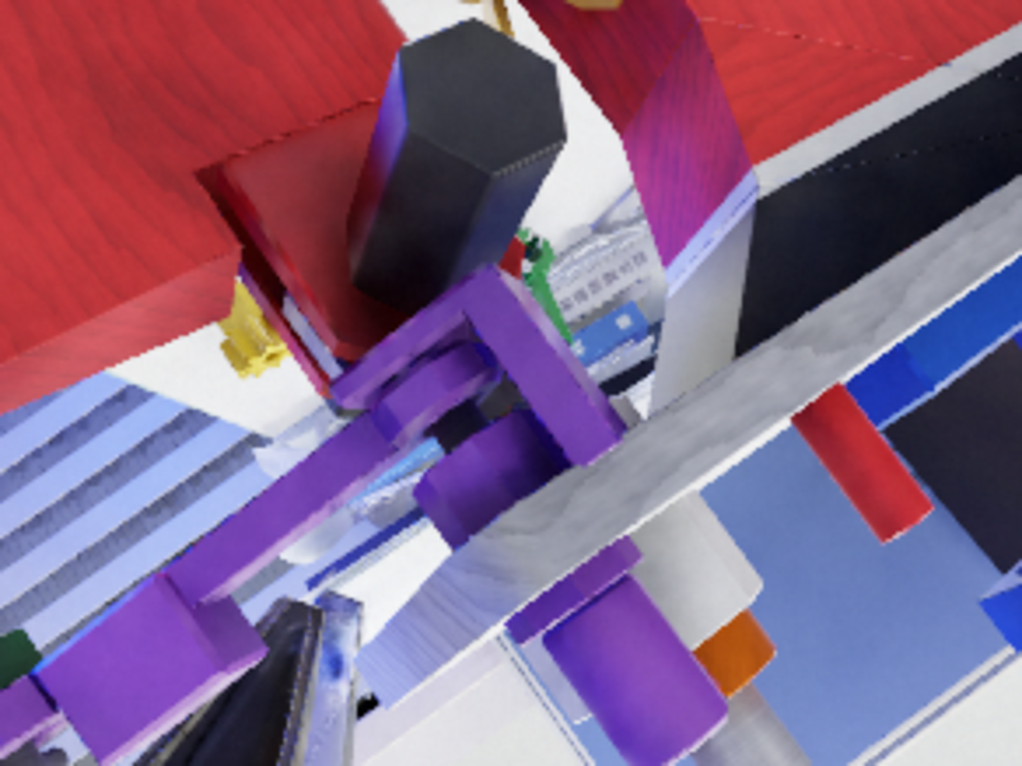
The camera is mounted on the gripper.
If you measured the purple-headed cylinder at [617, 648] with a tape, what would you get along its longest side (millimetres)?
My estimate is 22 millimeters.

will need to grip the purple-headed cylinder at [617, 648], how wide is it
Report lengths in millimetres.
Around 14 millimeters across.

Which is closer to where the photo was taken from, the red rectangular block at [12, 208] or the red upright block at [901, 99]?
The nearer one is the red rectangular block.

